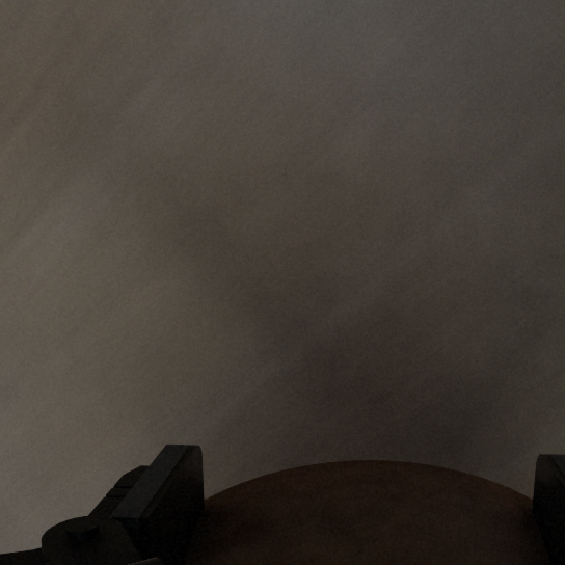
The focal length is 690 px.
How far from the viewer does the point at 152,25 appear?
7.61 inches

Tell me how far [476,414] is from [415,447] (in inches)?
1.04

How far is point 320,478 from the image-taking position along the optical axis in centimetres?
14.8

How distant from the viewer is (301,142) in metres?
0.204

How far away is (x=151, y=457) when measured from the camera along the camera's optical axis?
26.9cm

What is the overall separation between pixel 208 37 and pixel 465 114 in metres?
0.073

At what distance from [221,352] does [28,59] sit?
106 millimetres

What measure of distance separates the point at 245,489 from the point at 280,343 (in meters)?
0.089

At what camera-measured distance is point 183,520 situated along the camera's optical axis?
13.3 centimetres

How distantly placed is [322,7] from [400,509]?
0.128 metres

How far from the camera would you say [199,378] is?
248mm

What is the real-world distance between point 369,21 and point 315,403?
5.05 inches

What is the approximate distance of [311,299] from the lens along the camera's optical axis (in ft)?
0.749

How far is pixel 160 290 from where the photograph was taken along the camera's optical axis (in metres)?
0.232

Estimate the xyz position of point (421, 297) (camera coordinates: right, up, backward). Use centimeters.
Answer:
(4.5, -0.5, -22.4)

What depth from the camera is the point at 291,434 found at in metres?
0.257

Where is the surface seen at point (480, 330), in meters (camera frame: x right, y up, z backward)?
(0.067, -0.017, -0.227)

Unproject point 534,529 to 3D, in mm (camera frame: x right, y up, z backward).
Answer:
(52, -51, -135)
